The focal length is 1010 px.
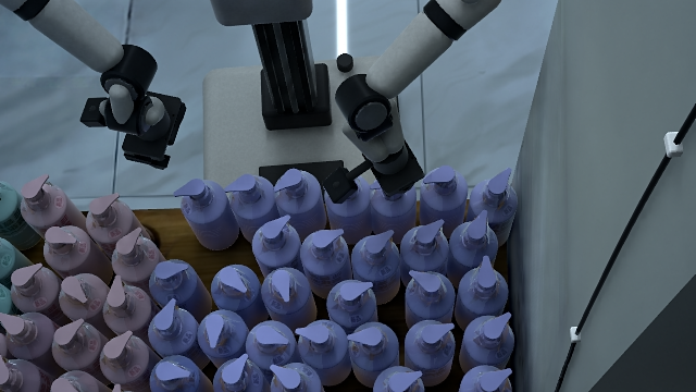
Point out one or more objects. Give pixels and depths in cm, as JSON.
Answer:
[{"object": "purple pump bottle", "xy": [482, 343], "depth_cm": 157.4}]

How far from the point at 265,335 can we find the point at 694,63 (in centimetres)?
101.9

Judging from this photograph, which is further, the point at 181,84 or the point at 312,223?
the point at 181,84

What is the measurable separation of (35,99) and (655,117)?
7.269 feet

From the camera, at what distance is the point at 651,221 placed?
30.64 inches

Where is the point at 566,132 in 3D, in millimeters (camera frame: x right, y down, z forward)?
(258, -75, 1196)

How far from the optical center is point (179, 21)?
276.3cm

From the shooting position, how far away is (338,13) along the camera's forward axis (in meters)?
2.746

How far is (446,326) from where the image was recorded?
1.560 m

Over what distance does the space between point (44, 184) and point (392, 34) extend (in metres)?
1.229

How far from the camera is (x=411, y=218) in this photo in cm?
175.2

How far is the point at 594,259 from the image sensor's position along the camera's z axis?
3.340 ft

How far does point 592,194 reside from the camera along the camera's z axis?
1029 mm

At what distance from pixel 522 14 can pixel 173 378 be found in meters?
1.576

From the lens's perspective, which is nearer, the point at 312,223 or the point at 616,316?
the point at 616,316

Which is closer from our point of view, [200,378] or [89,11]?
[200,378]

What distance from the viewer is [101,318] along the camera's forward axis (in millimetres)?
1693

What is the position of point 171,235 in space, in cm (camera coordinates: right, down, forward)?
(-32.7, 7.3, 186.9)
